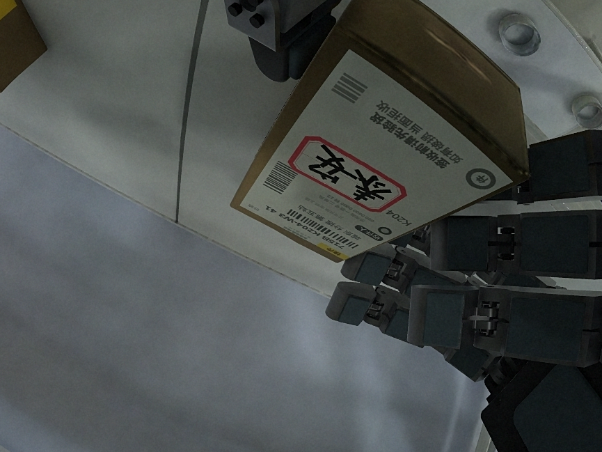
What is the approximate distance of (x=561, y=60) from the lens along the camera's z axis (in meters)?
0.53

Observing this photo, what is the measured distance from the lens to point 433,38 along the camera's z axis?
0.10m

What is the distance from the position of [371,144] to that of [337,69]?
0.105ft

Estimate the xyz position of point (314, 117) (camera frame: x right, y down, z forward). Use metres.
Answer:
(0.004, -0.038, 0.113)

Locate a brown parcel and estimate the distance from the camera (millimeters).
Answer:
(358, 163), 126 millimeters

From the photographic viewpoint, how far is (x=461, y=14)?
565 mm

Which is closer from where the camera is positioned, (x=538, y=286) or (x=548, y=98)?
(x=538, y=286)

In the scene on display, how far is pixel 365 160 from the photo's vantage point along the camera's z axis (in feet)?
0.40

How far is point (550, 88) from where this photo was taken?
605mm

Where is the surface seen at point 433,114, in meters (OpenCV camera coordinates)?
(0.040, -0.034, 0.092)

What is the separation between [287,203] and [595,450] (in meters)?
0.21

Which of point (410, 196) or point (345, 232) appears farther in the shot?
point (345, 232)

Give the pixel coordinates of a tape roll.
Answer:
(513, 21)

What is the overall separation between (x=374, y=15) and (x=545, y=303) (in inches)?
4.50

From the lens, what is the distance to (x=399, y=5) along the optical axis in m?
0.10

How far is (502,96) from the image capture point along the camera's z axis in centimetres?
10.6

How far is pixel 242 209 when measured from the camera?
7.97 inches

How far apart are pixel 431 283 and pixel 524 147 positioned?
5.11 inches

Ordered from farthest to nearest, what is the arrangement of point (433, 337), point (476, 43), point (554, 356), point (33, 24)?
1. point (476, 43)
2. point (33, 24)
3. point (433, 337)
4. point (554, 356)
